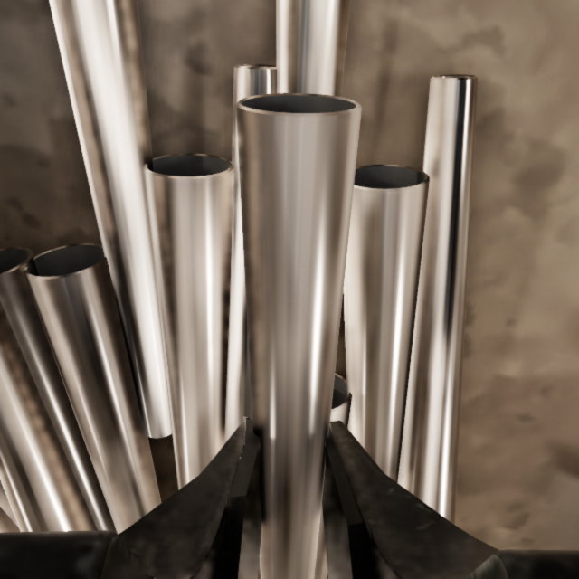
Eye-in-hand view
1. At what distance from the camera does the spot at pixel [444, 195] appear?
around 5.6 in
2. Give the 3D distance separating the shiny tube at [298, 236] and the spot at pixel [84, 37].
around 2.5 in
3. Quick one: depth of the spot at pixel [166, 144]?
around 5.9 in
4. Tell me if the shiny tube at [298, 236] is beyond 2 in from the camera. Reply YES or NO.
YES
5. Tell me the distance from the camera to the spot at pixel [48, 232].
around 6.2 in
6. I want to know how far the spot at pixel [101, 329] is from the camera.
around 6.0 in
